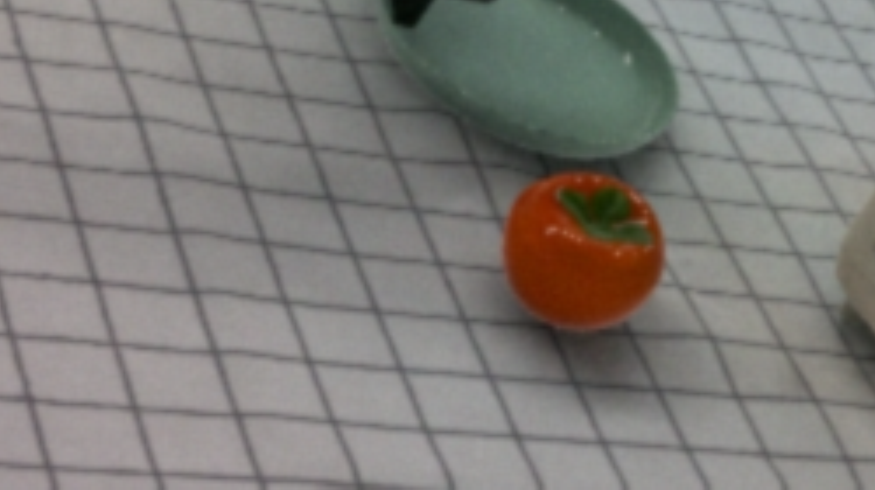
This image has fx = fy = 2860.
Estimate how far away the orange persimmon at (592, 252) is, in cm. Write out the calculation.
Real size ~ 8.0 cm
Endpoints: (500, 252), (665, 252)
Size in pixels = 665 - 500 = 165 px
Depth = focal length * real size / size in pixels = 2860 * 8.0 / 165 = 138.7 cm
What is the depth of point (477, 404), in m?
1.322
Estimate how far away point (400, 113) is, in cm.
148.8
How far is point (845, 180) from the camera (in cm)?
164.1
